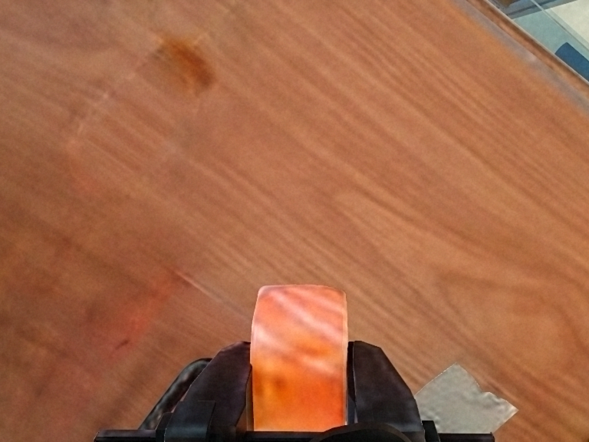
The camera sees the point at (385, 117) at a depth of 0.286 m.
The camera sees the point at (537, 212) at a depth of 0.293 m.
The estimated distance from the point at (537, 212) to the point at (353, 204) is 0.092 m.
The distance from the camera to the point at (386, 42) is 0.278 m.
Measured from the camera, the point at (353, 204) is 0.297 m away.
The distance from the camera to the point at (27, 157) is 0.300 m.
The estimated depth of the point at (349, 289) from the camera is 0.308 m.
